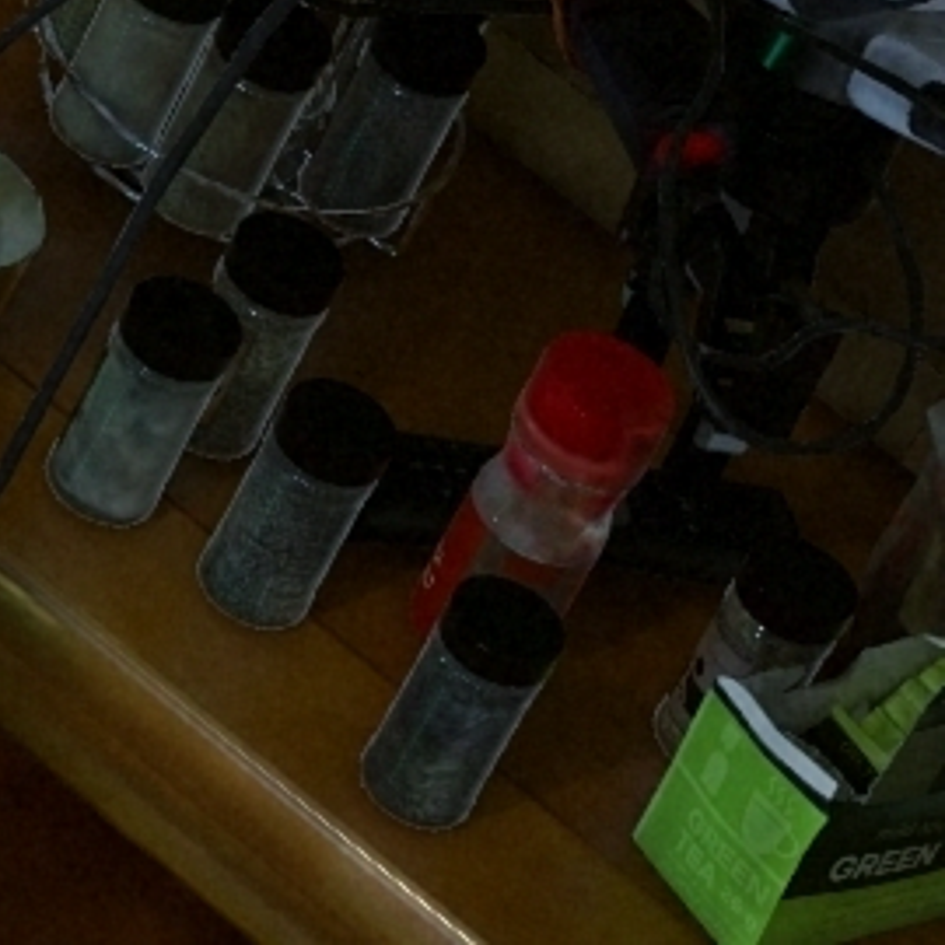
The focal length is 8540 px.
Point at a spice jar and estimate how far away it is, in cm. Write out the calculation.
Location: (421, 761)
Edge pixels: (392, 705), (493, 762)
Size in the image = sqrt((493 - 392)^2 + (762 - 705)^2) = 116 px
Actual size ≈ 4.2 cm
Depth = focal length * actual size / size in the image = 8540 * 4.2 / 116 = 309.2 cm
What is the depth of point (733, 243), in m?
3.153
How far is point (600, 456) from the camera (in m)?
3.103
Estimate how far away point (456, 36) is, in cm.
329.1
